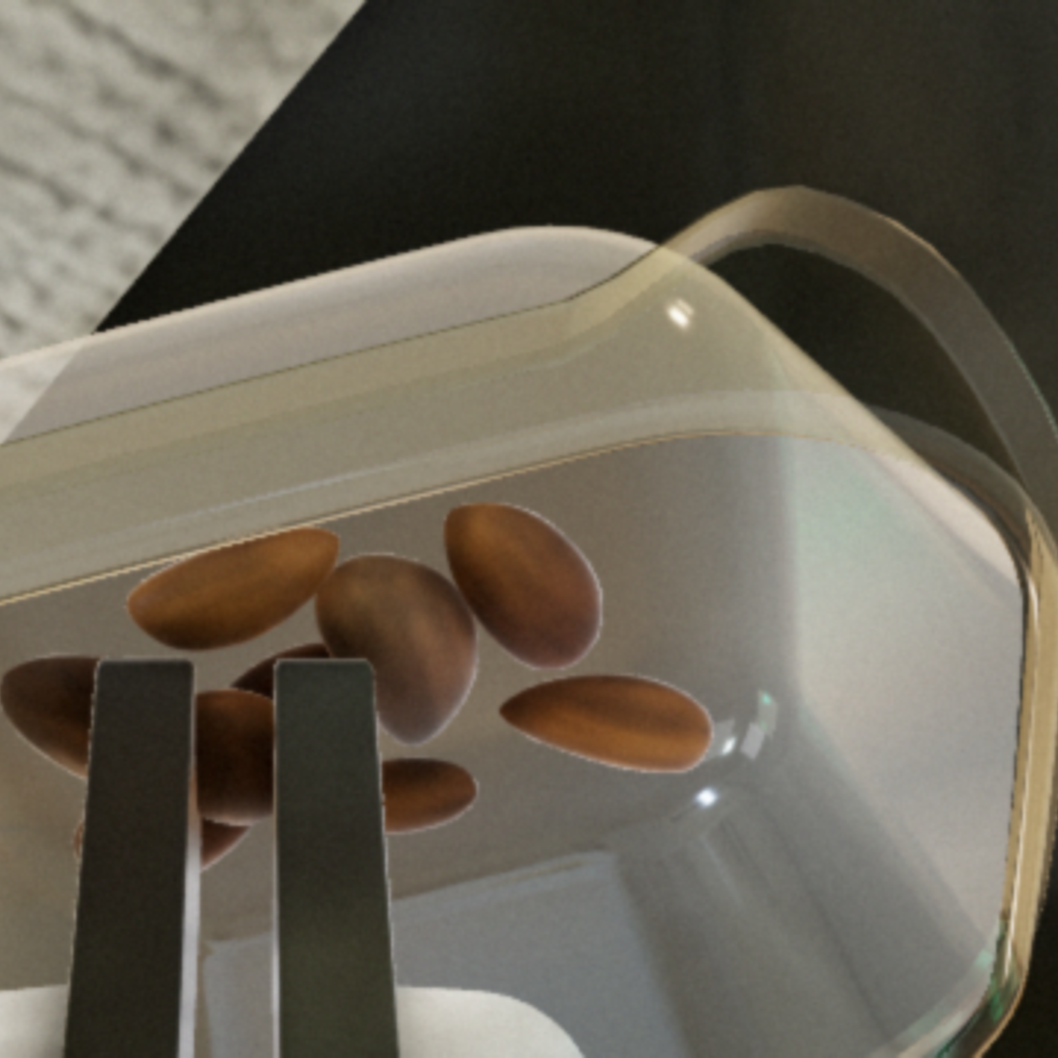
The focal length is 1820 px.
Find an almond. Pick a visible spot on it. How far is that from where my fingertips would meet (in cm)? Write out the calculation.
Where the fingertips would meet: pixel (242, 742), depth: about 14.0 cm
Almond: pixel (674, 727), depth: about 15.1 cm
Forward = object depth - fingertip depth = 15.1 - 14.0 = 1.1 cm
Right of the fingertips: about 3.6 cm
Down from the fingertips: about 0.0 cm
Straight-line distance = sqrt(forward^2 + right^2 + down^2) = sqrt(1.1^2 + 3.6^2 + 0.0^2) = 3.8 cm
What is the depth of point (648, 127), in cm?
12.3
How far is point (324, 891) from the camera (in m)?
0.118
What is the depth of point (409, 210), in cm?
12.5
